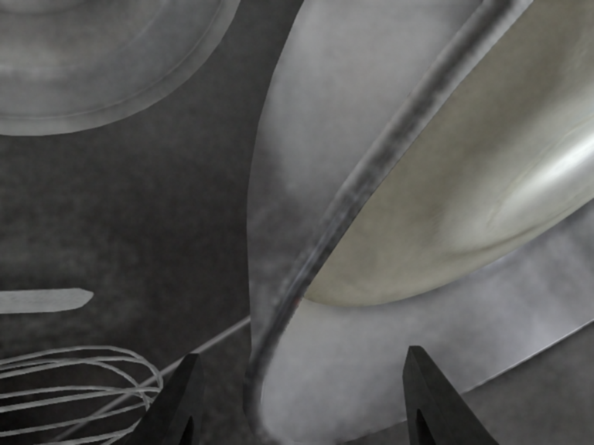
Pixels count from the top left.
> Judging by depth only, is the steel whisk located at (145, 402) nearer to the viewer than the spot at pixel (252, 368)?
No.
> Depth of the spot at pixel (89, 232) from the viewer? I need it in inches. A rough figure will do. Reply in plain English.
From the lens, the spot at pixel (89, 232) is about 7 in away.
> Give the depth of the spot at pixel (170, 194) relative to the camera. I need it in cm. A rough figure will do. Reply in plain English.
The spot at pixel (170, 194) is at a depth of 17 cm.
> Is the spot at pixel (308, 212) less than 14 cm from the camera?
Yes.
